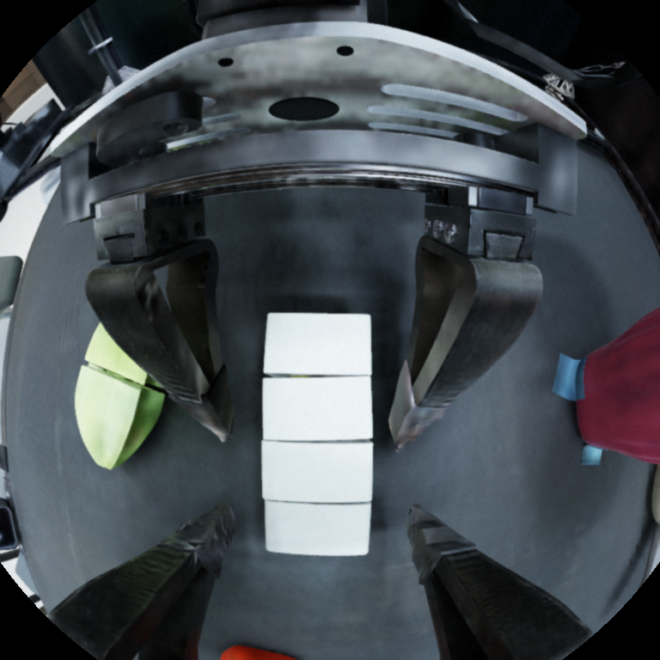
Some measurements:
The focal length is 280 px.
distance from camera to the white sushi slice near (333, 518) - 3.1 in
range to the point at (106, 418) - 3.7 in
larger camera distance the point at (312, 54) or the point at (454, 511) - the point at (454, 511)
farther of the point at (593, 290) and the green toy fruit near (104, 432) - the point at (593, 290)
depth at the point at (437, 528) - 2.7 in
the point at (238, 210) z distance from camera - 6.1 in
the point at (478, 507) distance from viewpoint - 4.3 in
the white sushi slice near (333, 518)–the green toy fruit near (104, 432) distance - 4.2 in
